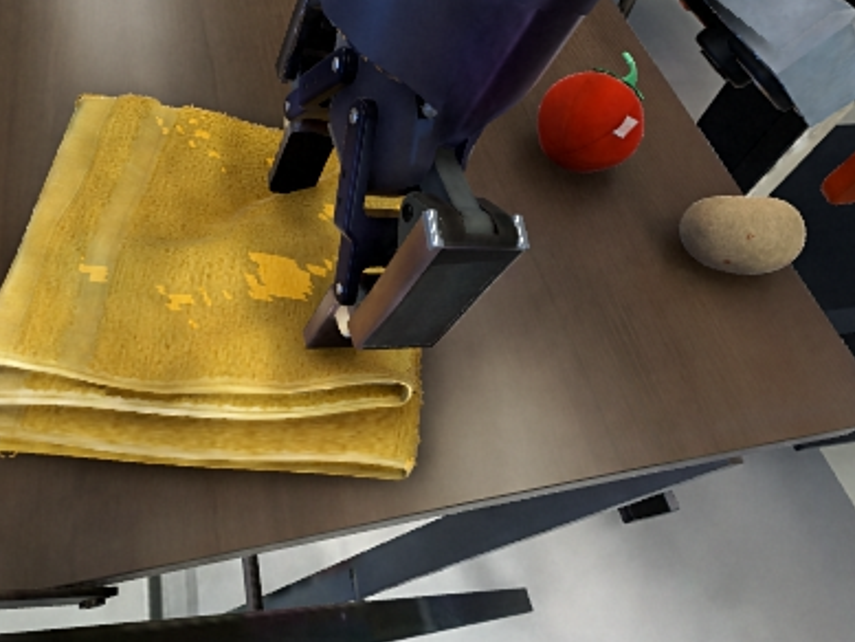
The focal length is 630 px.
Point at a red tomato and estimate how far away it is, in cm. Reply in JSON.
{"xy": [583, 119], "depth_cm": 31.4}
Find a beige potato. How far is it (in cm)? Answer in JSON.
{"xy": [759, 218], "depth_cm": 29.9}
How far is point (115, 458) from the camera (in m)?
0.23
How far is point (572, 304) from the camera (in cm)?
30.2
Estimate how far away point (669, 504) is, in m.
0.89
